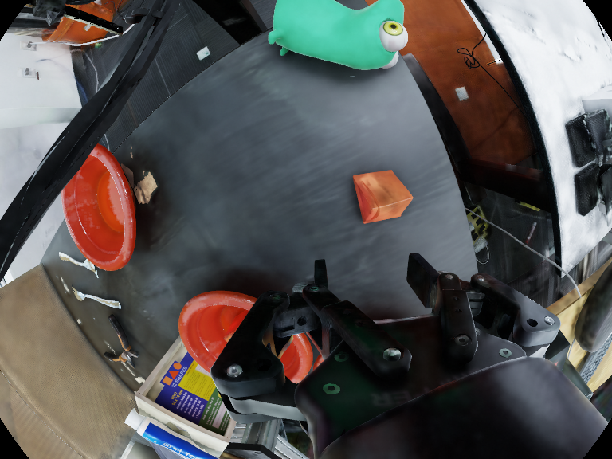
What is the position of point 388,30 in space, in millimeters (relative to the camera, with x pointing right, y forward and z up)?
(63, 139, 152)

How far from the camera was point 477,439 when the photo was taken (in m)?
0.021

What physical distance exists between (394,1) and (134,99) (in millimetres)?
1333

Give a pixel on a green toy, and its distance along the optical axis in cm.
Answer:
(377, 21), 13.9 cm

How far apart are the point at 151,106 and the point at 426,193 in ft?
4.143

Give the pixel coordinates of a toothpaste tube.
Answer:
(183, 446)

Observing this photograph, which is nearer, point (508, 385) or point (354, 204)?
point (508, 385)

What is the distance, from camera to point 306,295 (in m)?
0.112

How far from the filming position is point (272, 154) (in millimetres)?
246

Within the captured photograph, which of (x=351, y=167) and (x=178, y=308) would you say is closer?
(x=351, y=167)

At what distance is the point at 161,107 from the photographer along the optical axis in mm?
238

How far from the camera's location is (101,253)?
0.273 m

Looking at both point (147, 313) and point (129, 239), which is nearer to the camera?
point (129, 239)

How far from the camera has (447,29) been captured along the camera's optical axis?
2.264 feet

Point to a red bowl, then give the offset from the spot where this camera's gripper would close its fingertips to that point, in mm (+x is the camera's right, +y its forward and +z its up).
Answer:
[99, 211], offset (-366, 126, 53)

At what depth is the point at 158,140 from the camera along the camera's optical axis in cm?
25.2

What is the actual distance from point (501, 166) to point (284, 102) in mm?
681

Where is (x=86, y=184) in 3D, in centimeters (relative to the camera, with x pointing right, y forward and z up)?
(-32.8, 26.3, 6.7)

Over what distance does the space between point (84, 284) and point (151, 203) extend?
1.011 ft

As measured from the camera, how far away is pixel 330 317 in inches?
3.51
